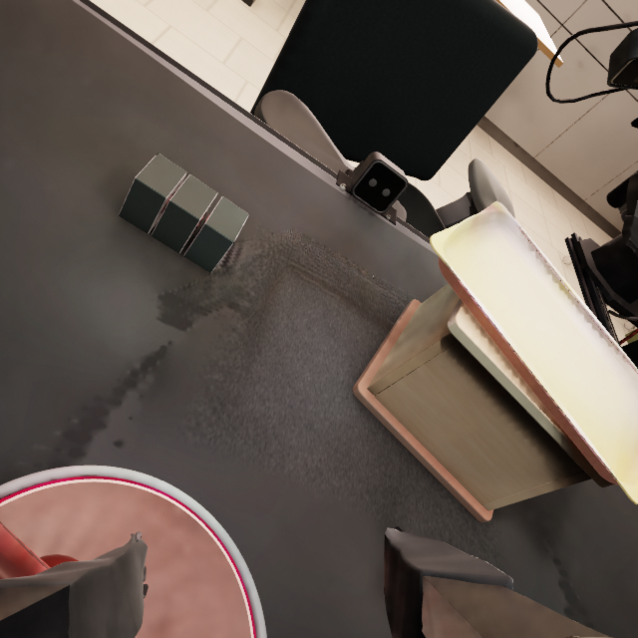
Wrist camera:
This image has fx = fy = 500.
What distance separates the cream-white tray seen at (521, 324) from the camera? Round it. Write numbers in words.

thirty-five centimetres

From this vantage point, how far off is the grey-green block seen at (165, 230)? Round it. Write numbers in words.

thirty-four centimetres

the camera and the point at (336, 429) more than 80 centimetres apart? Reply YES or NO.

NO

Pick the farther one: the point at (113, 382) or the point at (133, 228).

the point at (133, 228)

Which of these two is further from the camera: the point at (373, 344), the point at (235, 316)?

the point at (373, 344)

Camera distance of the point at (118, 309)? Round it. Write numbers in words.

thirty centimetres

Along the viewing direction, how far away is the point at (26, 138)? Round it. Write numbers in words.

thirty-three centimetres

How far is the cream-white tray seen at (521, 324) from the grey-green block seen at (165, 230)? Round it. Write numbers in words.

twenty-five centimetres

